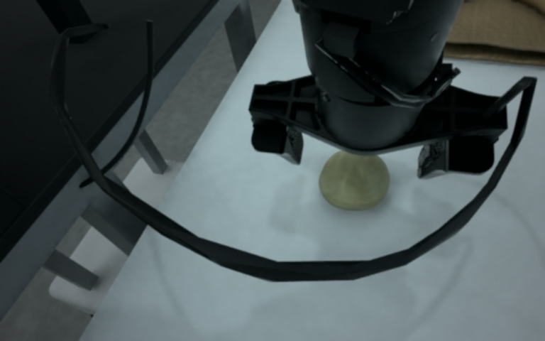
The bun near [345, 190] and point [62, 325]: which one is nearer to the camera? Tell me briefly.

The bun near [345, 190] is closer.

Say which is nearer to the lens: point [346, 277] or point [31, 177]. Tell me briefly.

Point [346, 277] sits closer.

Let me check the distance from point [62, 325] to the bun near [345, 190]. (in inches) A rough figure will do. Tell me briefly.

Looks like 47 inches.

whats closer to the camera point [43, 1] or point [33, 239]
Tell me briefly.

That would be point [33, 239].

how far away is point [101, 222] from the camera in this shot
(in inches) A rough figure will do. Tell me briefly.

Around 12 inches.

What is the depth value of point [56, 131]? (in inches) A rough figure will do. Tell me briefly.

Roughly 11 inches.

